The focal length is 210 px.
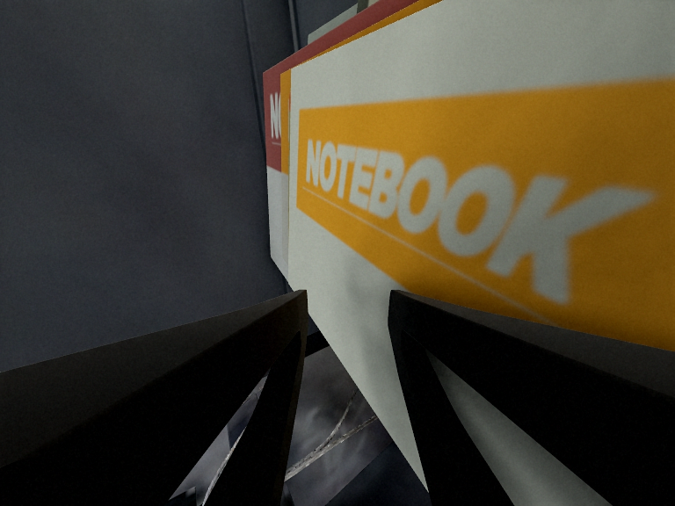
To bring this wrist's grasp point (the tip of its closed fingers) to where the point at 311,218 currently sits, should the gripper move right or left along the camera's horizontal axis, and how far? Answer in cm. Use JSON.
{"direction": "left", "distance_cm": 1.8}

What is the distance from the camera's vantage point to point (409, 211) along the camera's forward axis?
61mm

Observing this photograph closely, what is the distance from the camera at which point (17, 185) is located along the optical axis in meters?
0.15

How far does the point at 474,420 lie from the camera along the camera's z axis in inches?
2.17

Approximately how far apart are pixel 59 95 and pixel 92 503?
28.2 centimetres

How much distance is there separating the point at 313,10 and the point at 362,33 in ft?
0.69

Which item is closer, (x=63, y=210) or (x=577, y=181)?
(x=577, y=181)

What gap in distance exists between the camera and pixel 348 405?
22.0 cm

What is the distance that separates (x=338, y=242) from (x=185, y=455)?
0.08 meters

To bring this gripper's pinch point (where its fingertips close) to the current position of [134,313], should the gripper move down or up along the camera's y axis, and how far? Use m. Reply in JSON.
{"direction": "down", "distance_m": 0.037}

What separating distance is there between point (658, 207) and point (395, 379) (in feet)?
0.26

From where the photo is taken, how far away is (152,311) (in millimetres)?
197

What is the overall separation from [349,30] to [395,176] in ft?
0.23

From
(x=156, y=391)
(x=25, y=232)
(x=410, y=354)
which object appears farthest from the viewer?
(x=25, y=232)

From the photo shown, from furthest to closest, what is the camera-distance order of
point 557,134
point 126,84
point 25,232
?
point 126,84 → point 25,232 → point 557,134

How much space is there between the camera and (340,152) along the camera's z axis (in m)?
0.08

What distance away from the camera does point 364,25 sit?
0.08 meters

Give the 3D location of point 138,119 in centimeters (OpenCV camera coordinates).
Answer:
(-17.6, -11.8, 18.2)

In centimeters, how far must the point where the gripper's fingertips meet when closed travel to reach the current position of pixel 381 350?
2.6

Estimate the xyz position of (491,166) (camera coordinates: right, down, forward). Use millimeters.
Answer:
(32, -18, 43)

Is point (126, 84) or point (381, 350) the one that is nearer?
point (381, 350)

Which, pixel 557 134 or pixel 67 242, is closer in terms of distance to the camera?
pixel 557 134

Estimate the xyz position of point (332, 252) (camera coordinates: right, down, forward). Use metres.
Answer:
(-0.002, 0.000, 0.102)

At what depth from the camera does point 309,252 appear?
12.4 cm

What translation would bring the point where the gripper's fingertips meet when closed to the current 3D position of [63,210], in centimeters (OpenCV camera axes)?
(-22.1, -5.3, 9.1)

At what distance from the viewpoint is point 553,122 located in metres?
0.04
